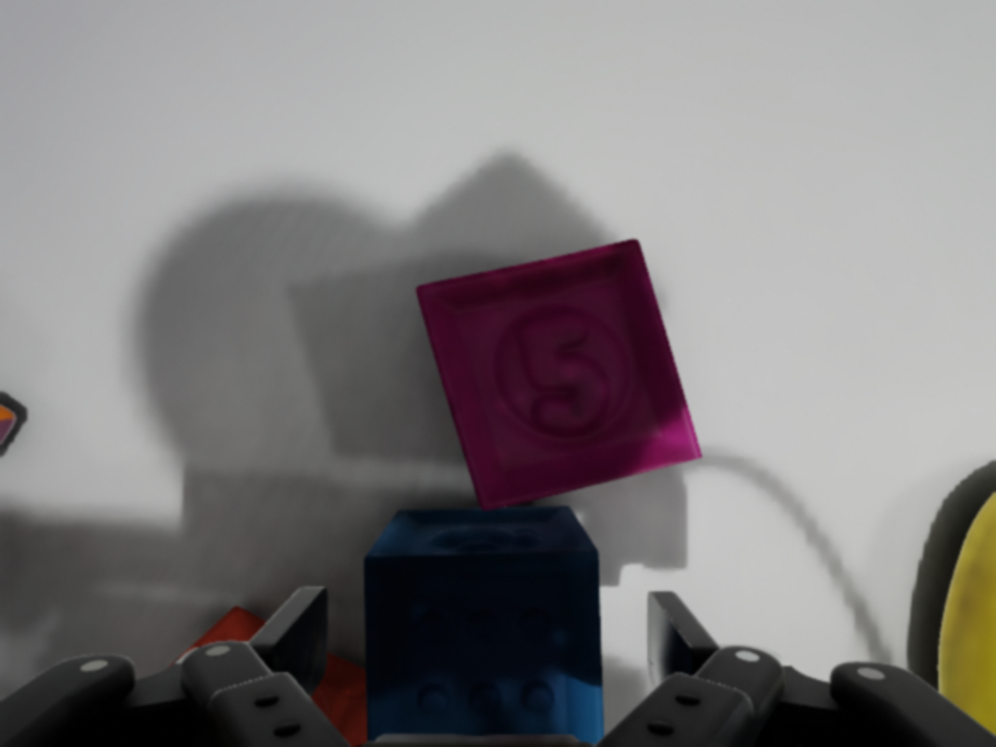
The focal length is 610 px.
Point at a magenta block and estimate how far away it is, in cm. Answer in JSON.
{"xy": [551, 396], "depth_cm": 14.6}
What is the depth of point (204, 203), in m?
0.195
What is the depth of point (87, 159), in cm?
19.5
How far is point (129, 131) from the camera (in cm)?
19.5
